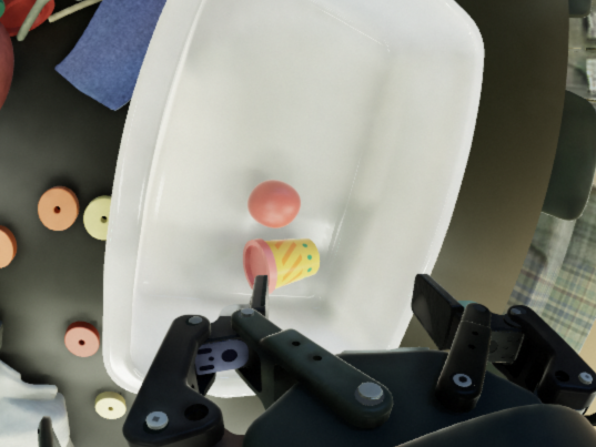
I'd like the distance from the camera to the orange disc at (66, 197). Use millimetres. 203 millimetres.
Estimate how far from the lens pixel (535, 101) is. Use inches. 20.6 inches.
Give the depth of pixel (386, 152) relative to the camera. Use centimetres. 31.0 centimetres.
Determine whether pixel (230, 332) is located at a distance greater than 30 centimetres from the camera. No.
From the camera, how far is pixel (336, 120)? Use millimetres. 309 millimetres.
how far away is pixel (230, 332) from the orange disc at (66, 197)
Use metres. 0.191 metres.
